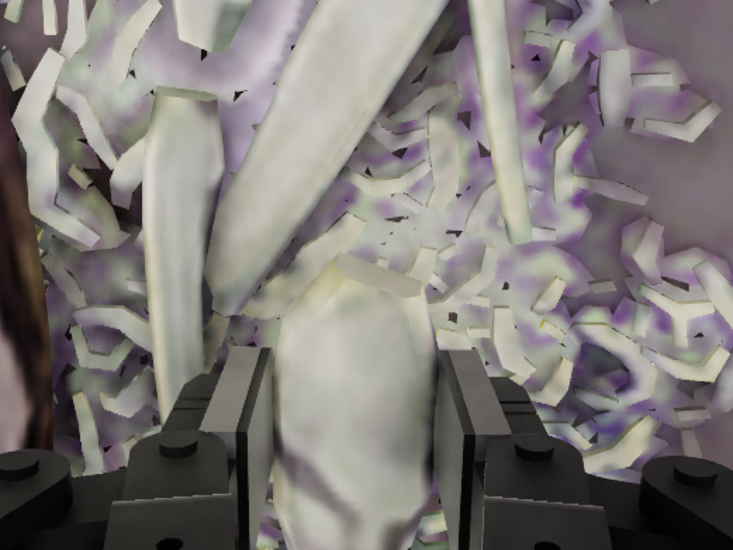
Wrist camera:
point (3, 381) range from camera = 17 cm
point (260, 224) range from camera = 17 cm
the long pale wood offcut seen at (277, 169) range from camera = 16 cm
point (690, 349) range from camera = 18 cm
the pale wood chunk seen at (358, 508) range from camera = 16 cm
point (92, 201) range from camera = 17 cm
